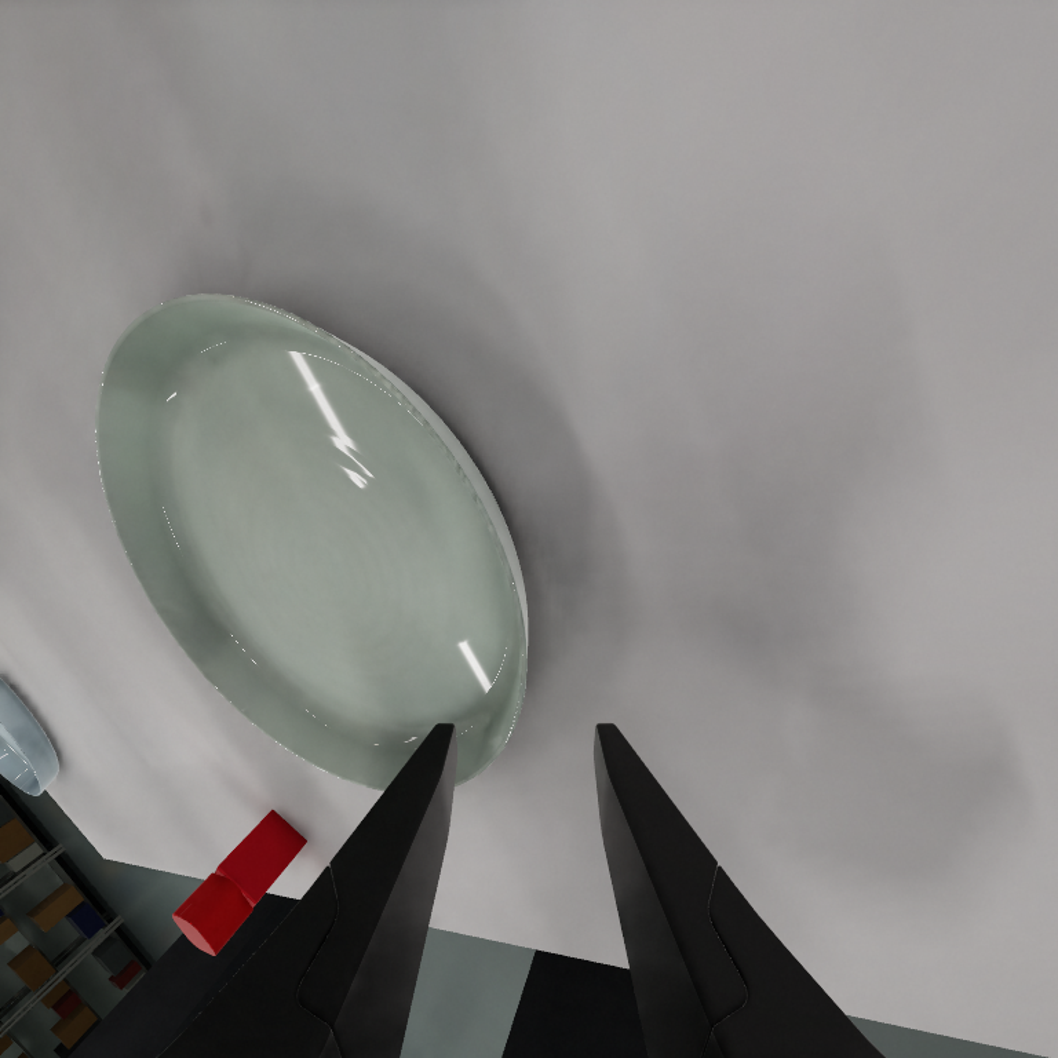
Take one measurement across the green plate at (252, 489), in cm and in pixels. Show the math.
Real size ≈ 18.0 cm
Opposite edges: (137, 317), (493, 761)
Size in the image = √((493 − 137)² + (761 − 317)²) = 569 px
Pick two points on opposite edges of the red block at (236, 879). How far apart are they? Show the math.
Real size ≈ 3.0 cm
Opposite edges: (220, 863), (258, 900)
Size in the image = √((258 − 220)² + (900 − 863)²) = 53 px
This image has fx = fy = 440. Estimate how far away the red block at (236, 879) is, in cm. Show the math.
Distance = focal length × real size / size in the image = 440 × 3.0 / 53 = 24.9 cm
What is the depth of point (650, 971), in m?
0.064
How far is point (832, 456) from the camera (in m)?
0.094
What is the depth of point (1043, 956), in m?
0.119
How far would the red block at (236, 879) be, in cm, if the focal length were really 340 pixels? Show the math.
Distance = focal length × real size / size in the image = 340 × 3.0 / 53 = 19.2 cm
